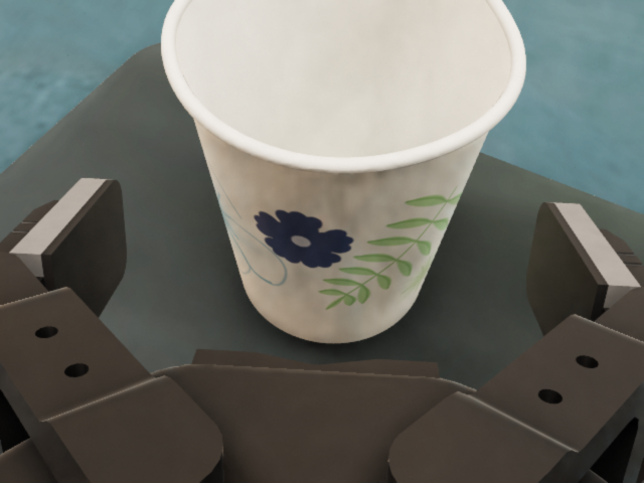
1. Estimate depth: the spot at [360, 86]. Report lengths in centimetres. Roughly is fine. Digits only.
19
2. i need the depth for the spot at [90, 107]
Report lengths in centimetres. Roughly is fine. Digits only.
25
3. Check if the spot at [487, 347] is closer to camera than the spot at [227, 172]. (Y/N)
N
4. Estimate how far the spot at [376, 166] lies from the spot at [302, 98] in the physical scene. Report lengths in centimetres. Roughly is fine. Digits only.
8
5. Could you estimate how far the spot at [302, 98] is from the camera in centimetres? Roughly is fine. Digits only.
20
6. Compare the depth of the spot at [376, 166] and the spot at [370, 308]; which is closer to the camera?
spot at [376, 166]
